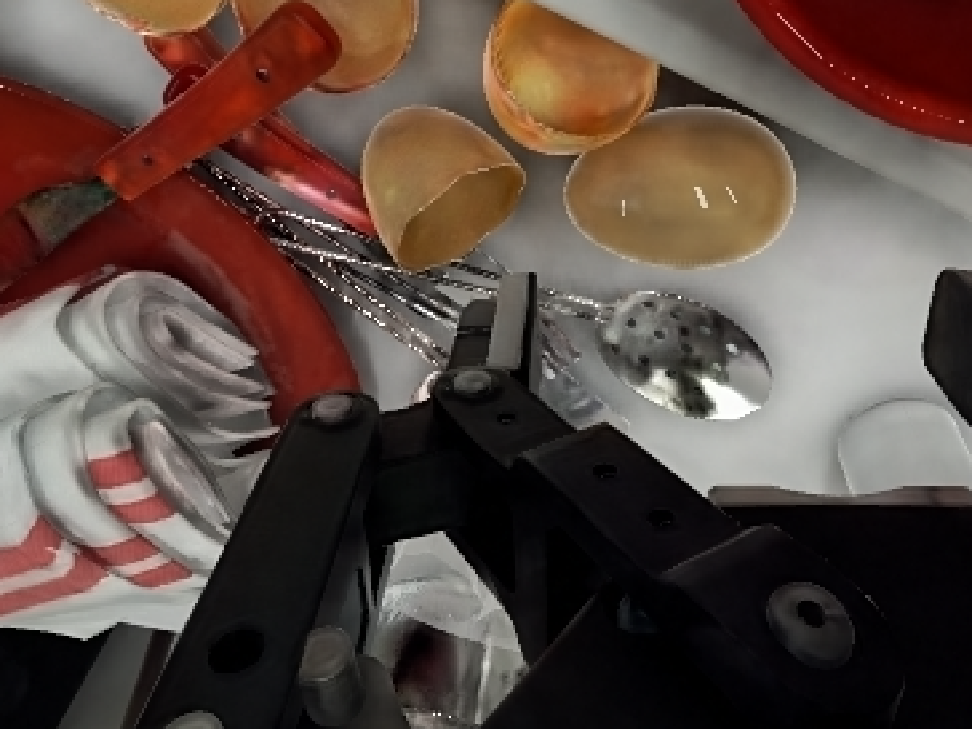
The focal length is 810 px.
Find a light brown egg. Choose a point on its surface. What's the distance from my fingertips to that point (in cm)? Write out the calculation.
Where the fingertips would meet: at (724, 295), depth ≈ 16.7 cm
Light brown egg: at (668, 169), depth ≈ 20.4 cm
Ahead = object depth - fingertip depth = 20.4 - 16.7 = 3.7 cm
Right of the fingertips ≈ -0.5 cm
Down from the fingertips ≈ -3.0 cm
Total distance = √(ahead² + right² + down²) = √(3.7² + (-0.5)² + (-3.0)²) = 4.8 cm
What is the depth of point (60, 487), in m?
0.240
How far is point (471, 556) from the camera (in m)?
0.114
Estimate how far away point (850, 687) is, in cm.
6.2
